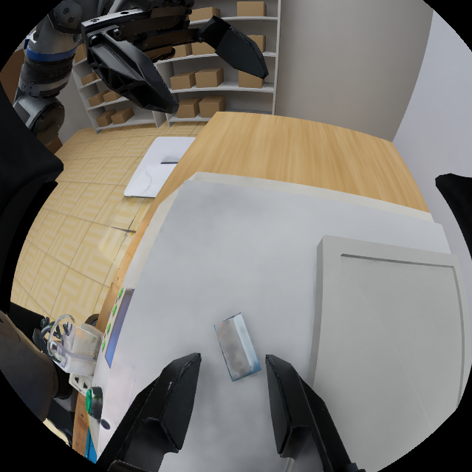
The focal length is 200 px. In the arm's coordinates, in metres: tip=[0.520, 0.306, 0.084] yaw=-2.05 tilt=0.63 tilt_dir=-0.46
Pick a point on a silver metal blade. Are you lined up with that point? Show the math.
Silver metal blade: pixel (239, 340)
Where the gripper would land if lowered straight down: (234, 356)
Gap right in the picture ≈ 0.003 m
Gap up in the picture ≈ 0.009 m
Picture right, in the arm's axes = (cos(yaw), sin(yaw)) = (cos(-2.05), sin(-2.05)) = (-0.461, -0.887)
Picture up, in the arm's axes = (-sin(yaw), cos(yaw)) = (0.887, -0.461)
Move = gap right × picture right + gap up × picture up = 0.003 × (-0.461, -0.887) + 0.009 × (0.887, -0.461) = (0.007, -0.007) m
New position = tip + move = (0.520, 0.306) + (0.007, -0.007) = (0.527, 0.299) m
Distance to move = √(0.007² + (-0.007)²) = 0.010 m
Lined up (within 0.02 m)? 0.010 < 0.02, so yes
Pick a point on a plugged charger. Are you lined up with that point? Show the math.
Plugged charger: pixel (80, 363)
Where the gripper would land if lowered straight down: (234, 356)
Gap right in the picture ≈ -0.174 m
Gap up in the picture ≈ -0.049 m
Picture right, in the arm's axes = (cos(yaw), sin(yaw)) = (cos(-2.05), sin(-2.05)) = (-0.461, -0.887)
Picture up, in the arm's axes = (-sin(yaw), cos(yaw)) = (0.887, -0.461)
Move = gap right × picture right + gap up × picture up = -0.174 × (-0.461, -0.887) + (-0.049) × (0.887, -0.461) = (0.037, 0.177) m
New position = tip + move = (0.520, 0.306) + (0.037, 0.177) = (0.557, 0.483) m
Distance to move = √(0.037² + 0.177²) = 0.181 m
Lined up (within 0.02 m)? 0.181 ≥ 0.02, so no
